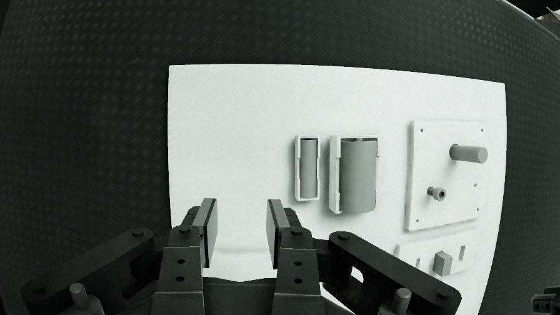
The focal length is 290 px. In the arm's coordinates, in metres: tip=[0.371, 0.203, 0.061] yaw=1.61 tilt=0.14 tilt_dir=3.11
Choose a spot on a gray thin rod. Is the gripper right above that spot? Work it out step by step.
Gray thin rod: at (307, 166)
Going straight down, the gripper lands at: (242, 186)
Error right in the picture ≈ 0.054 m
Error up in the picture ≈ 0.020 m
Picture right, in the arm's axes = (cos(yaw), sin(yaw)) = (cos(1.61), sin(1.61)) = (-0.039, 0.999)
Picture up, in the arm's axes = (-sin(yaw), cos(yaw)) = (-0.999, -0.039)
Move = error right · picture right + error up · picture up = 0.054 · (-0.039, 0.999) + 0.020 · (-0.999, -0.039) = (-0.022, 0.053) m
New position = tip + move = (0.371, 0.203) + (-0.022, 0.053) = (0.349, 0.256) m
Distance to move = √((-0.022)² + 0.053²) = 0.057 m
Lined up (within 0.02 m)? 0.057 ≥ 0.02, so no
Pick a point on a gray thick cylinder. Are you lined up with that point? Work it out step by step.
Gray thick cylinder: at (361, 155)
Going straight down, the gripper lands at: (242, 186)
Error right in the picture ≈ 0.093 m
Error up in the picture ≈ 0.030 m
Picture right, in the arm's axes = (cos(yaw), sin(yaw)) = (cos(1.61), sin(1.61)) = (-0.039, 0.999)
Picture up, in the arm's axes = (-sin(yaw), cos(yaw)) = (-0.999, -0.039)
Move = error right · picture right + error up · picture up = 0.093 · (-0.039, 0.999) + 0.030 · (-0.999, -0.039) = (-0.034, 0.092) m
New position = tip + move = (0.371, 0.203) + (-0.034, 0.092) = (0.337, 0.295) m
Distance to move = √((-0.034)² + 0.092²) = 0.098 m
Lined up (within 0.02 m)? 0.098 ≥ 0.02, so no
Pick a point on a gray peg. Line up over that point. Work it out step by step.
Gray peg: at (471, 152)
Going straight down, the gripper lands at: (242, 186)
Error right in the picture ≈ 0.208 m
Error up in the picture ≈ 0.034 m
Picture right, in the arm's axes = (cos(yaw), sin(yaw)) = (cos(1.61), sin(1.61)) = (-0.039, 0.999)
Picture up, in the arm's axes = (-sin(yaw), cos(yaw)) = (-0.999, -0.039)
Move = error right · picture right + error up · picture up = 0.208 · (-0.039, 0.999) + 0.034 · (-0.999, -0.039) = (-0.042, 0.206) m
New position = tip + move = (0.371, 0.203) + (-0.042, 0.206) = (0.329, 0.409) m
Distance to move = √((-0.042)² + 0.206²) = 0.210 m
Lined up before the move (within 0.02 m)? 0.210 ≥ 0.02, so no
